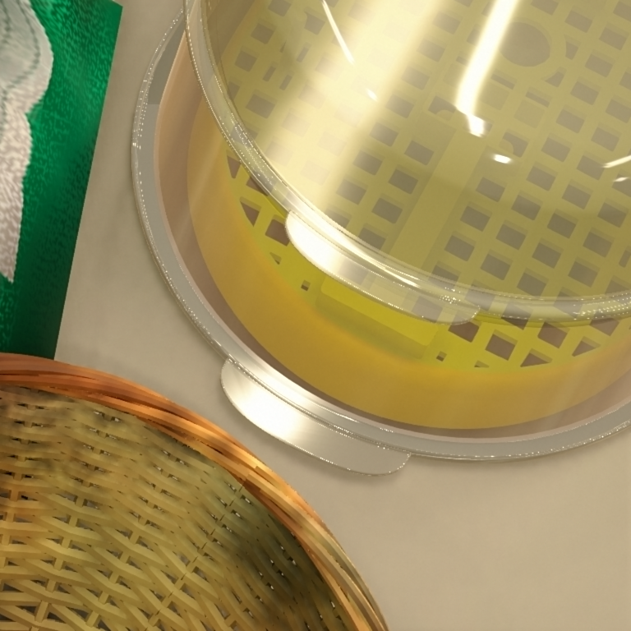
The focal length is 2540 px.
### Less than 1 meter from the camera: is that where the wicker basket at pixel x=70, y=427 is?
Yes.

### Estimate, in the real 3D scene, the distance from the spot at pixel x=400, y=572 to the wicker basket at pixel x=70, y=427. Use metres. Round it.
The distance separating the spot at pixel x=400, y=572 and the wicker basket at pixel x=70, y=427 is roughly 0.10 meters.

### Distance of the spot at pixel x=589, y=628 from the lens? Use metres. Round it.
Seen from the camera, the spot at pixel x=589, y=628 lies at a depth of 0.66 meters.

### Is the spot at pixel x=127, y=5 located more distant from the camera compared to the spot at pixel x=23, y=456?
Yes.

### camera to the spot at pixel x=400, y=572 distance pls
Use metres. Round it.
From where the picture was taken, the spot at pixel x=400, y=572 is about 0.65 meters away.

